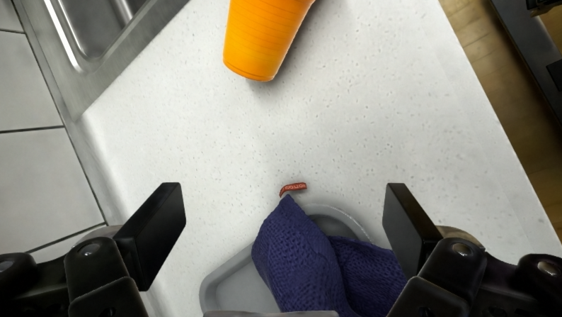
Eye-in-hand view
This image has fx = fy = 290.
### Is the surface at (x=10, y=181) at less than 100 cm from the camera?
Yes

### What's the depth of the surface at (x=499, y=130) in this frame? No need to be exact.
~23 cm

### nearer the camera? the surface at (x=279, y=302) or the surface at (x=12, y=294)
The surface at (x=12, y=294)

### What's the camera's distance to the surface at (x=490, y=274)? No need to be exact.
~8 cm

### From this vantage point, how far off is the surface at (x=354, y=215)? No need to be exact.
~32 cm

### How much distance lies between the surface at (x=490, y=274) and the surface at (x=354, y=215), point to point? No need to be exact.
~24 cm

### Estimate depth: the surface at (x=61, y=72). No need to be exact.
~55 cm

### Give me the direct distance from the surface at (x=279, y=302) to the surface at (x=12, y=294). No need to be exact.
~26 cm

